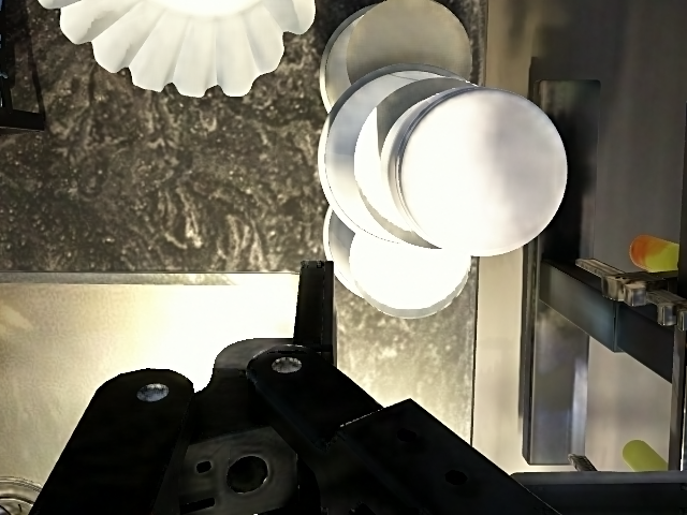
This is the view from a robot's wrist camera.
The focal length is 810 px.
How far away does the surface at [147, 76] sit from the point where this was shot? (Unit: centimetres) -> approximately 44 cm
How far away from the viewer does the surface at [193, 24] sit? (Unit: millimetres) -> approximately 471 mm
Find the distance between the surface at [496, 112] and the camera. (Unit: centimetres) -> approximately 21 cm
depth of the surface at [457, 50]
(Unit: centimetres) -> approximately 39 cm
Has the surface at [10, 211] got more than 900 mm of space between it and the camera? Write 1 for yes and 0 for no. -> 0
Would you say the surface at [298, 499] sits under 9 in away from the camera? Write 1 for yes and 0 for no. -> 1
